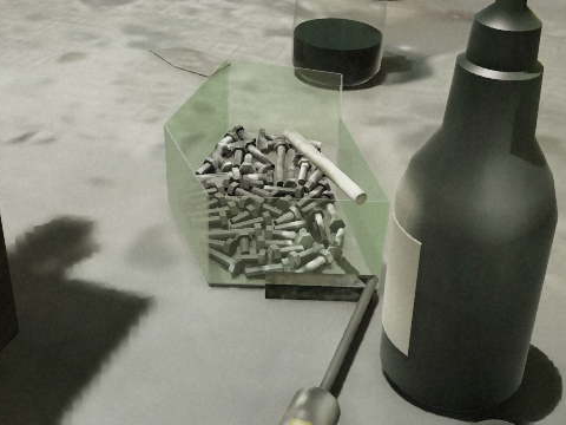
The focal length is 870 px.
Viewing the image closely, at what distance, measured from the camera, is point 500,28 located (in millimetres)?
319

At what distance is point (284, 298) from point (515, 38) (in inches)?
7.94

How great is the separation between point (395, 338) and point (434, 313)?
31 mm

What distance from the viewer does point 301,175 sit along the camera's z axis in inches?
22.08

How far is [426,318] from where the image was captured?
37.4cm

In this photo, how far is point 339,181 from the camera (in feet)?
1.466

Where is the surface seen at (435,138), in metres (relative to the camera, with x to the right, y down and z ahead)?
(0.063, -0.030, 0.356)

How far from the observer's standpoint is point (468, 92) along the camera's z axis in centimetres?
33.4

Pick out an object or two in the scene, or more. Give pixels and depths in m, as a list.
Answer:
- bolt [282,150]: 0.586 m
- dark squeeze bottle [480,281]: 0.354 m
- flat scrap [208,63]: 0.725 m
- screwdriver [310,398]: 0.373 m

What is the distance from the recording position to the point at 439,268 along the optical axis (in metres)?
0.358

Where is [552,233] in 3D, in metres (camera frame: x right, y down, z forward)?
(0.113, 0.009, 0.360)

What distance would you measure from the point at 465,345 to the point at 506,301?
0.027m

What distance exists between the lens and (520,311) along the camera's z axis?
0.370 meters

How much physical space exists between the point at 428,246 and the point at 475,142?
1.87 inches

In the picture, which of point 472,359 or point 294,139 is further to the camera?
point 294,139

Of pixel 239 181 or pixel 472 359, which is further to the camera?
pixel 239 181

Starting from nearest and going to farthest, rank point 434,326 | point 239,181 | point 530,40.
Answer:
point 530,40, point 434,326, point 239,181

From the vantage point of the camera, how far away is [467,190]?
1.122 feet
